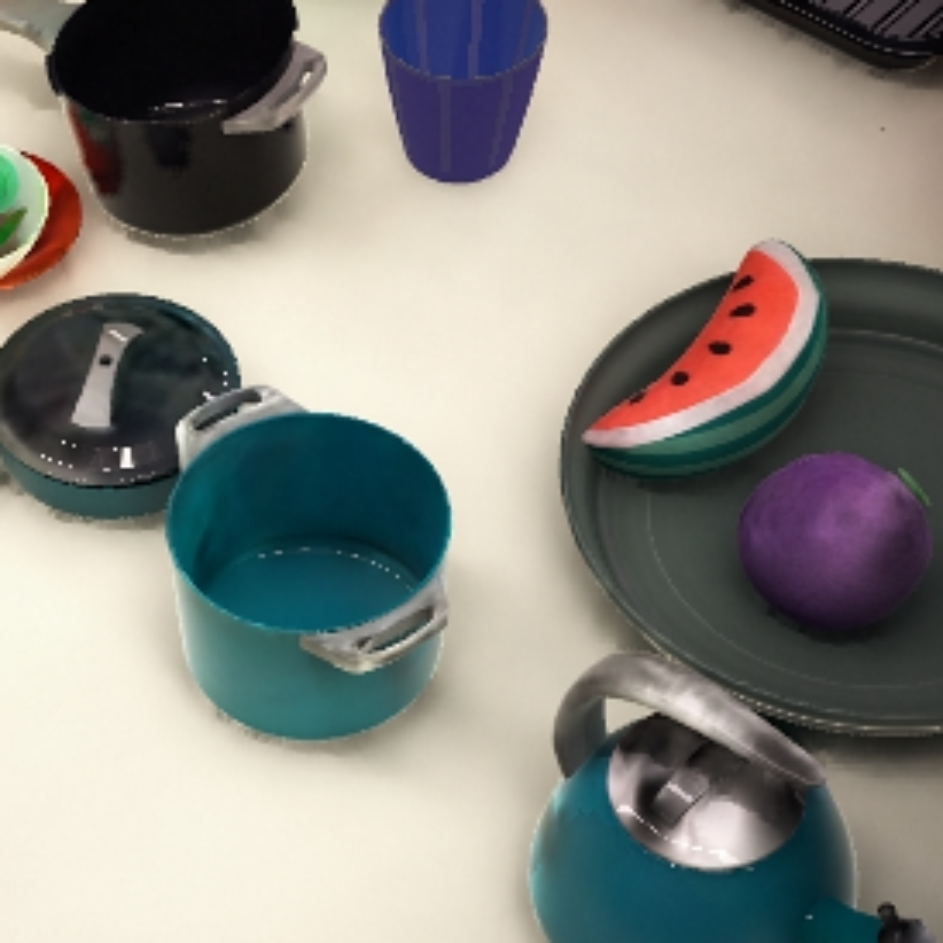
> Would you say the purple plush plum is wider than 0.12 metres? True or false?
False
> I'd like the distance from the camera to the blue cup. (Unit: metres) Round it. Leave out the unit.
1.34
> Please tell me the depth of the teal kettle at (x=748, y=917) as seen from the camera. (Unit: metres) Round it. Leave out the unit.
1.00
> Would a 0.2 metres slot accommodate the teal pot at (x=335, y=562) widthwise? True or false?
True
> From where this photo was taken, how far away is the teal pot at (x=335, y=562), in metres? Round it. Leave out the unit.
1.19
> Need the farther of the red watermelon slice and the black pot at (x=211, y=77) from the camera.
black pot
